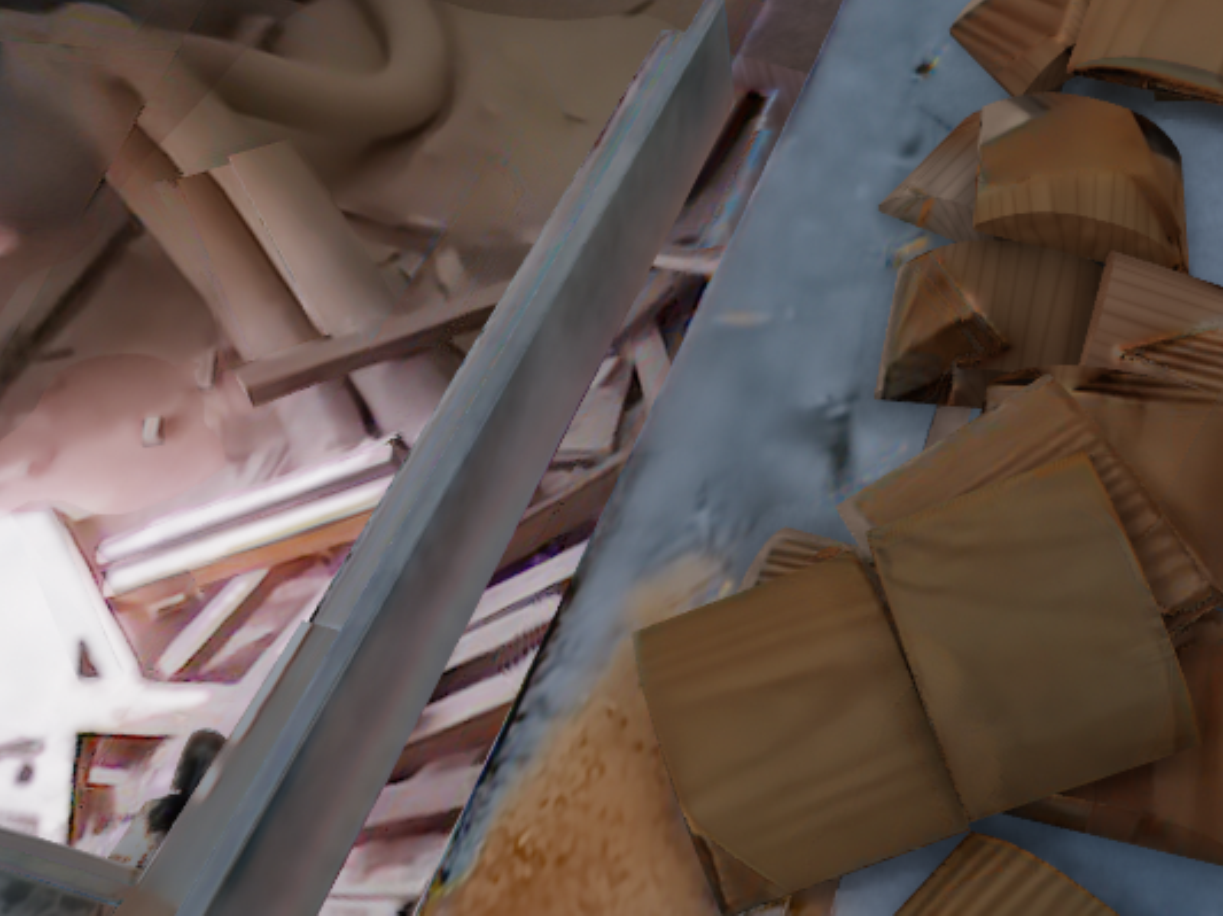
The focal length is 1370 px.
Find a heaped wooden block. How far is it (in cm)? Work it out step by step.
Location: (1056, 196)
Edge pixels: (977, 163), (1183, 191)
Apparent span = sqrt((1183 - 977)**2 + (191 - 163)**2) = 208 px
Real span ~ 11.8 cm
Depth = focal length * real span / apparent span = 1370 * 11.8 / 208 = 77.7 cm
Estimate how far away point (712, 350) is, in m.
0.764
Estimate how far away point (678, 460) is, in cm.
71.5
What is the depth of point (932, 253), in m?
0.761
